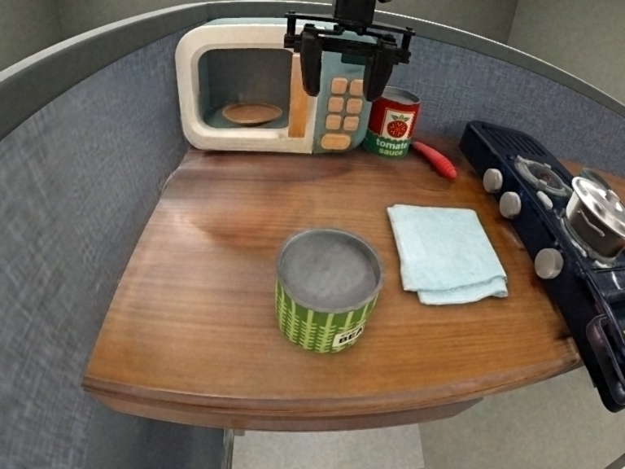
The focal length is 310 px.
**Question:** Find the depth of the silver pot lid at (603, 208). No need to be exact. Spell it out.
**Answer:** twenty centimetres

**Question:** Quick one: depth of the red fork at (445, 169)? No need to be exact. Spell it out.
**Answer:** thirty-six centimetres

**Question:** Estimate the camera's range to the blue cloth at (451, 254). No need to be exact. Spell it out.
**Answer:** twenty-six centimetres

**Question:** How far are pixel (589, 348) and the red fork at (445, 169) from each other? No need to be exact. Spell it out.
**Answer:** twenty-six centimetres

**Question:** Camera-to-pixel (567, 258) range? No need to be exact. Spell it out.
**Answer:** twenty-two centimetres

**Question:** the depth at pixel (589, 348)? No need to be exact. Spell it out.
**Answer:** eighteen centimetres

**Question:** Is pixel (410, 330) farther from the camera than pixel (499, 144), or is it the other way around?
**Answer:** pixel (499, 144)

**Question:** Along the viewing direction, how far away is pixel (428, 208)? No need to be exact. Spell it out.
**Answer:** thirty centimetres

